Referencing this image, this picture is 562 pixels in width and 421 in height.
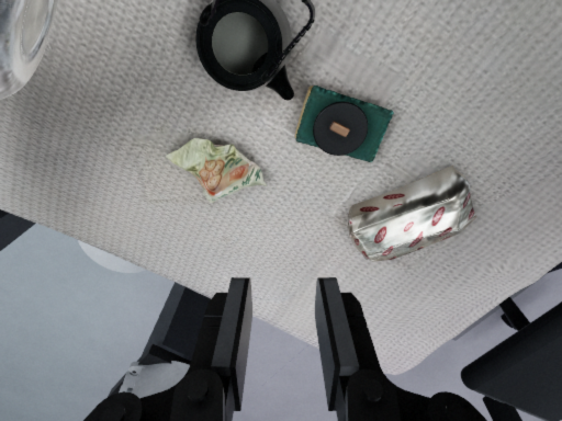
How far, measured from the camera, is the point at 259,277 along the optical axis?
1.665ft

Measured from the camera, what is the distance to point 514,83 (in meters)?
0.349

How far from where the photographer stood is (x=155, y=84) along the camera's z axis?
0.363 metres

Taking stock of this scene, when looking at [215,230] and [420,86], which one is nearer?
[420,86]

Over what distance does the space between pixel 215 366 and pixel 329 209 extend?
14.43 inches

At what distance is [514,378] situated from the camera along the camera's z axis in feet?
3.272

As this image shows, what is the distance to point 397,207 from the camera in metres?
0.401

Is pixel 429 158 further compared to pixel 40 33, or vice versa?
pixel 429 158

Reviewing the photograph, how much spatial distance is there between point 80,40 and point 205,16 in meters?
0.165

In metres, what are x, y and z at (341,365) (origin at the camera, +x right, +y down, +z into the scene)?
(0.016, 0.042, 0.085)

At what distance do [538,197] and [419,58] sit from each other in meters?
0.253

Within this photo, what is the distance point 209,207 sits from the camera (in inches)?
17.48

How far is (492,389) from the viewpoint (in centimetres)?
103.1

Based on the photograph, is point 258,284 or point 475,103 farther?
point 258,284

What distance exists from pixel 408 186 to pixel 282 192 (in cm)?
16.3

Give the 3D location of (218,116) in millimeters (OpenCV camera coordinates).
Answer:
(-74, -111, 378)

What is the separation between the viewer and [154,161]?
411 millimetres

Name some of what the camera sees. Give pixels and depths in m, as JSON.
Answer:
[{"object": "black kettle", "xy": [239, 44], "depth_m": 0.333}, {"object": "silver foil package", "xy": [445, 200], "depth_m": 0.384}, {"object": "kettle lid", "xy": [346, 127], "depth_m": 0.337}]
